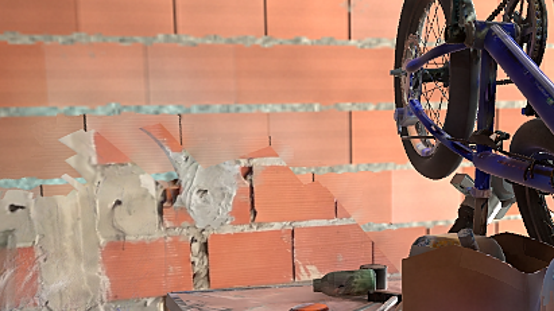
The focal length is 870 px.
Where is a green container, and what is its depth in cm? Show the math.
Position in the image: (349, 280)
Edge pixels: (323, 284), (375, 281)
Size in the image = sqrt((375 - 323)^2 + (284 - 281)^2) = 52 px
Actual size: about 11.2 cm
Depth = focal length * actual size / size in the image = 870 * 11.2 / 52 = 187.4 cm
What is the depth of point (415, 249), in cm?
116.9
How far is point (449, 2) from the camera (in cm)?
153.7
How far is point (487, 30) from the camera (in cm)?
138.4
